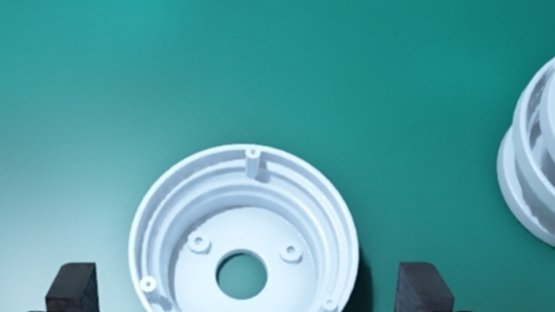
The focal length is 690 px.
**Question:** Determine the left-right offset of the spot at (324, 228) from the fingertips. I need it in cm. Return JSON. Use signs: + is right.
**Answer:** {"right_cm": 2}

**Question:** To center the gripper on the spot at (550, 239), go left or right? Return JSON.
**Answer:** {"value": "right"}

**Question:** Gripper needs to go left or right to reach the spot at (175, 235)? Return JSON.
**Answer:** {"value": "left"}

